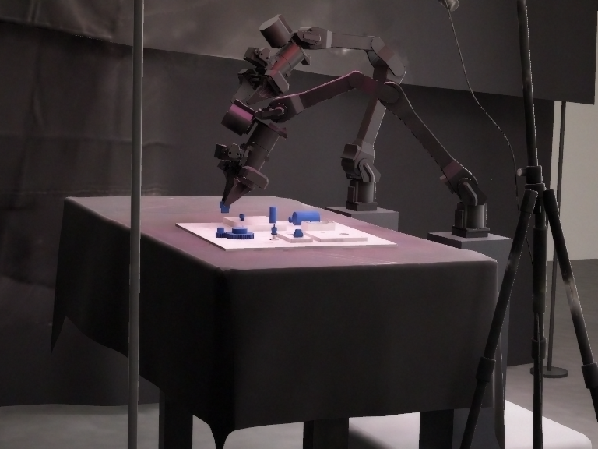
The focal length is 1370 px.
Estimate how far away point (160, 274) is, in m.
2.852
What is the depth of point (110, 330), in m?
3.189
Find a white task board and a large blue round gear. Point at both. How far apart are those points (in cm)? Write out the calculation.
White task board: at (262, 227), depth ≈ 305.5 cm
Large blue round gear: at (237, 235), depth ≈ 291.5 cm
Gap in the image plane ≈ 5.4 cm
Depth gap = 305.5 - 291.5 = 14.0 cm
Distance = √(gap in the image plane² + depth gap²) = √(5.4² + 14.0²) = 15.0 cm
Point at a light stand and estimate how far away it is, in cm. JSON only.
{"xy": [539, 199], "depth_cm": 273.8}
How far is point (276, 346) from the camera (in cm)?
258.6
